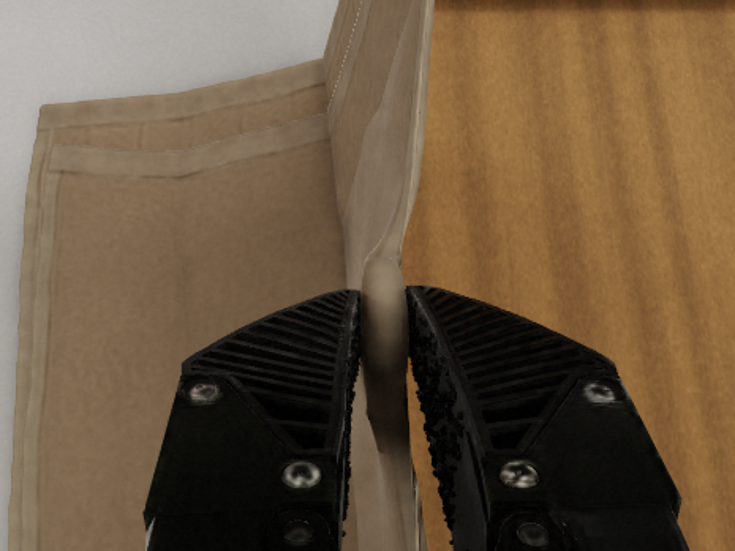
The z-distance from the camera to the spot at pixel <174, 438> is 113 millimetres.
For the spot at pixel <166, 393> versus the spot at pixel <678, 499>, the deeper object is the spot at pixel <166, 393>.
The distance from the camera to the spot at pixel <203, 532> is 96 millimetres.
Between the spot at pixel <675, 172> and the spot at pixel <321, 466>, the lens is nearest to the spot at pixel <321, 466>.
The spot at pixel <13, 297> is at a depth of 402 millimetres.
A string stretched from the spot at pixel <166, 393> to the spot at pixel <174, 438> would measure 277 millimetres.
Straight-line distance, the spot at pixel <678, 499> to the spot at pixel <203, 532>: 60 millimetres.
